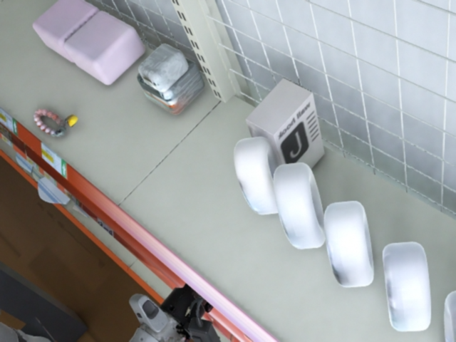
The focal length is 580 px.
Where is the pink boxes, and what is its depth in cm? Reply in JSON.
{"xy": [98, 40], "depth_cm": 118.7}
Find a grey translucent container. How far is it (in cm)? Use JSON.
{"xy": [189, 81], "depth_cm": 108.5}
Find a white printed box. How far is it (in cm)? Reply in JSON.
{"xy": [298, 135], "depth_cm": 88.1}
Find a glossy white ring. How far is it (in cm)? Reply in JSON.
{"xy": [292, 192], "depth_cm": 76.4}
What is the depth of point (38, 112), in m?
1.209
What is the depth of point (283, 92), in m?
0.868
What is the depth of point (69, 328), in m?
2.394
